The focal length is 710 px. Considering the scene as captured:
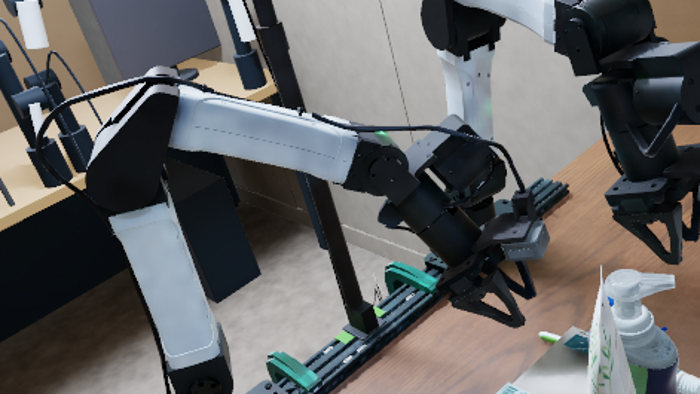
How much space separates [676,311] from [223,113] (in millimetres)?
627

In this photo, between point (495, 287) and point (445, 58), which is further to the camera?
point (445, 58)

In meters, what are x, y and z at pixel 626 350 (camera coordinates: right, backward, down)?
(0.238, -0.595, 0.132)

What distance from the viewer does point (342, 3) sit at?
6.727ft

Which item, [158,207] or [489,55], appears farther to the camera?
[489,55]

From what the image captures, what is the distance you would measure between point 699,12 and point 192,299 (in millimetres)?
1032

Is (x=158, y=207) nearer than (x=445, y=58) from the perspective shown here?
Yes

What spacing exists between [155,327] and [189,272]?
0.277 ft

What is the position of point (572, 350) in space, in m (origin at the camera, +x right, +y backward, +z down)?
(0.244, -0.760, 0.167)

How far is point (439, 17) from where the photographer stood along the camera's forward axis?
0.864 meters

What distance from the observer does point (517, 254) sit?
0.737m

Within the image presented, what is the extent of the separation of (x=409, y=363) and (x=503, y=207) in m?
0.349

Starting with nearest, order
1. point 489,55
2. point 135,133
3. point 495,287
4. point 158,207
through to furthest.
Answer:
1. point 135,133
2. point 158,207
3. point 495,287
4. point 489,55

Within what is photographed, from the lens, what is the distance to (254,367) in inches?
87.18

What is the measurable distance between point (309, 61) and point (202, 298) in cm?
163.8

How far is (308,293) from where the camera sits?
8.175 ft

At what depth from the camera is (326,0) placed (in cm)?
210.1

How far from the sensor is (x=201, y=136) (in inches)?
26.98

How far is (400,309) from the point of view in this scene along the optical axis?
40.29 inches

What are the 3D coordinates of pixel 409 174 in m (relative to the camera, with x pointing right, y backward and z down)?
(0.062, -0.740, -0.023)

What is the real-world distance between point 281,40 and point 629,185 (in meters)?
0.407

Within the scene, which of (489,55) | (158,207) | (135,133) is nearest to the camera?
(135,133)

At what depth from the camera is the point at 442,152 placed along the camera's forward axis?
29.98 inches
